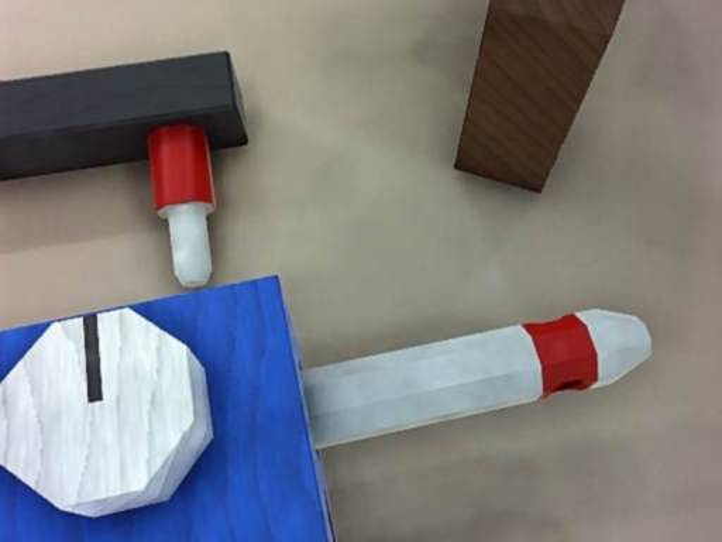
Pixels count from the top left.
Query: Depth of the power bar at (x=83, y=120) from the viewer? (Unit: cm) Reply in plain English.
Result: Its depth is about 16.4 centimetres.
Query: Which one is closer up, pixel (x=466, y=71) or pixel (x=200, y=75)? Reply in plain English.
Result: pixel (x=200, y=75)
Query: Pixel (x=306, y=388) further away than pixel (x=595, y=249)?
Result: no
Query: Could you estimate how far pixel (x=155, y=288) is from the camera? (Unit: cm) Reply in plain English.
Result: I'd estimate 17.2 centimetres.
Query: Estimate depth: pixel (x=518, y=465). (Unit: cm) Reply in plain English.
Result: About 15.4 centimetres from the camera.
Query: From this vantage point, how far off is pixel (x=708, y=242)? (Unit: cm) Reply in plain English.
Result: Pixel (x=708, y=242) sits about 17.7 centimetres away.
